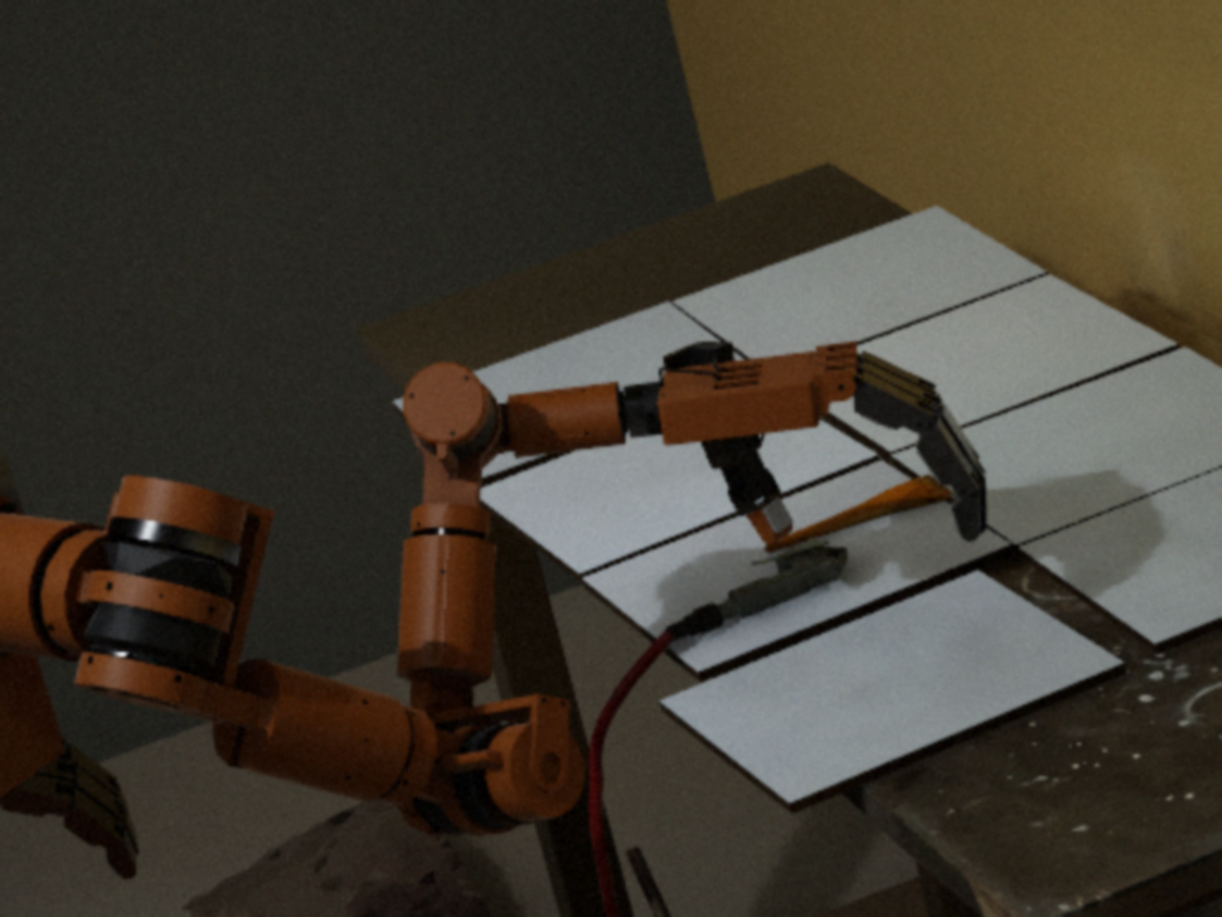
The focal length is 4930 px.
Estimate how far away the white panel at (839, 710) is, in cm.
408.8
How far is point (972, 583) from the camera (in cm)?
402.9
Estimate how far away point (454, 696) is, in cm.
384.0
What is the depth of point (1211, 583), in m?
3.92
